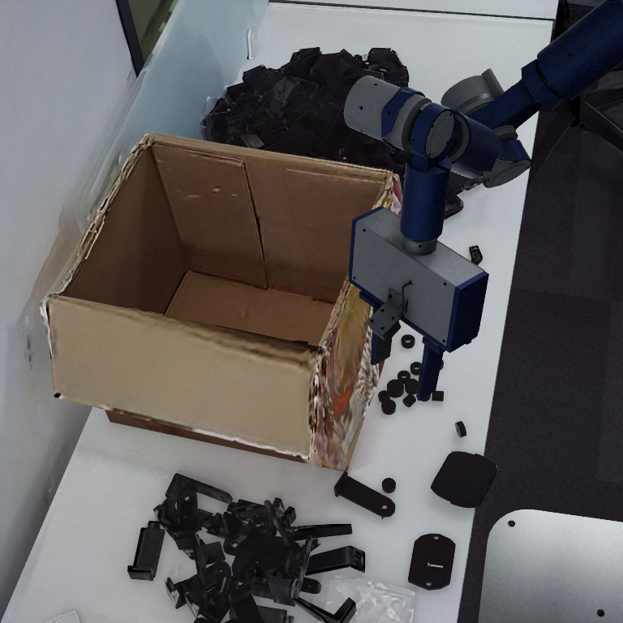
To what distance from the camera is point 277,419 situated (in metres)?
1.344

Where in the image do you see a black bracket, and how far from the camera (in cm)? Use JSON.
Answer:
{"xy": [204, 554], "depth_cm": 144.1}

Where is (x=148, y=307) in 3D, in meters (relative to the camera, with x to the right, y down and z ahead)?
(-0.251, -0.007, 1.640)

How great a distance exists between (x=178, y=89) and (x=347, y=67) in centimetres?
29.1

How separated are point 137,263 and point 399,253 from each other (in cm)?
60.8

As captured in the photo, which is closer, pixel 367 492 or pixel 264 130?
pixel 367 492

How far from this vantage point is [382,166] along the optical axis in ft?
5.707

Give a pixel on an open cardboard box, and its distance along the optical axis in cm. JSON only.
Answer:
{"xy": [244, 247], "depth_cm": 167.1}

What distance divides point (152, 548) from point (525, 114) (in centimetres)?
76.2

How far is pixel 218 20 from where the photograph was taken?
192.3cm

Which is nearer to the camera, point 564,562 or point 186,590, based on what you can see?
point 186,590

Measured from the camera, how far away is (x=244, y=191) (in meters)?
1.562

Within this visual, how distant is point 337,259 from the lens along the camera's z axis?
1.620 meters

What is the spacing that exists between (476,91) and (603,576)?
0.908 m

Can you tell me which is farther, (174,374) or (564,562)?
(564,562)

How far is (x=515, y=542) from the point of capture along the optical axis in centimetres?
181.2

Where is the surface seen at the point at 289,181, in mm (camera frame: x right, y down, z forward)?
(-32, -185, 1516)

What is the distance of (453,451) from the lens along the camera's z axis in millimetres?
1507

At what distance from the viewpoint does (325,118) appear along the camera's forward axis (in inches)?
68.08
